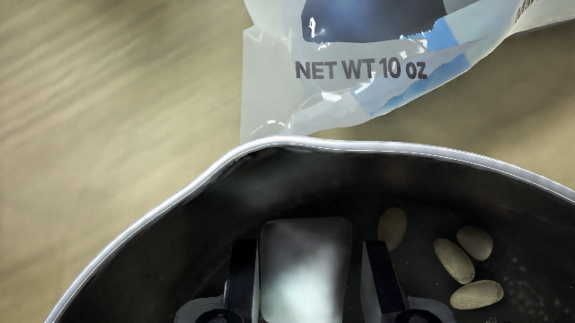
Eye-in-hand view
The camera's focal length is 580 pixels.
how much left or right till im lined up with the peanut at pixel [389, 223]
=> 2.6 cm right
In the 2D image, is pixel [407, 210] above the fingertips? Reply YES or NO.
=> YES
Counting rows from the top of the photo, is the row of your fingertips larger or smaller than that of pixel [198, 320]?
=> smaller
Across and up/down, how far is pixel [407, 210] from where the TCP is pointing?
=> 3.3 cm right, then 0.9 cm up
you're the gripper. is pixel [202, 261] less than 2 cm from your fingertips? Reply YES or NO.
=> NO
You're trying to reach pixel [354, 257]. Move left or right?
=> right
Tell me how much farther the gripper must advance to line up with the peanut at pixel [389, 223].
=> about 1.2 cm
